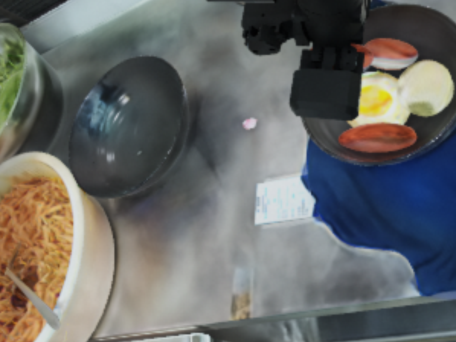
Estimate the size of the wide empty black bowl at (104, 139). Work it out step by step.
True span ≈ 23.5 cm
Opposite edges: (96, 198), (165, 59)
Span in pixels = √((165 - 96)² + (198 - 59)²) = 155 px
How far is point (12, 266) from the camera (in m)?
0.997
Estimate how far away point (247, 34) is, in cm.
58.3
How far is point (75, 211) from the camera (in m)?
0.880
